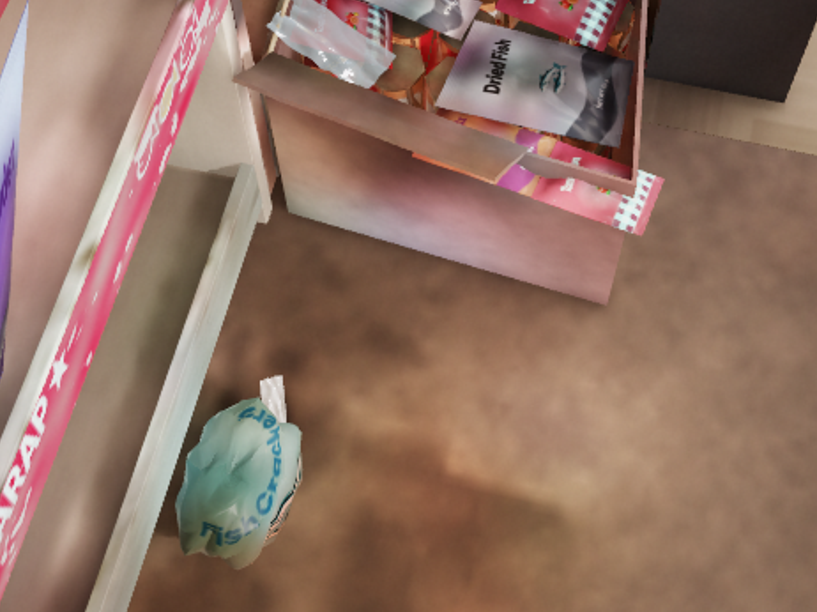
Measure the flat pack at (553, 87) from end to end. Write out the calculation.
Real size ≈ 14.5 cm
Edge pixels: (454, 63), (625, 105)
Size in the image = √((625 - 454)² + (105 - 63)²) = 176 px
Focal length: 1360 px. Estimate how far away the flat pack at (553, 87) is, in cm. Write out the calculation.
Distance = focal length · real size / size in the image = 1360 · 14.5 / 176 = 112.0 cm
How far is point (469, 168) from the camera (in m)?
1.013
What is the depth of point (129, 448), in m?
1.077
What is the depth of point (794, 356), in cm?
121.7
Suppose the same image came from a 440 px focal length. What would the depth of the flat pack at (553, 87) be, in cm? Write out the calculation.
Distance = focal length · real size / size in the image = 440 · 14.5 / 176 = 36.2 cm
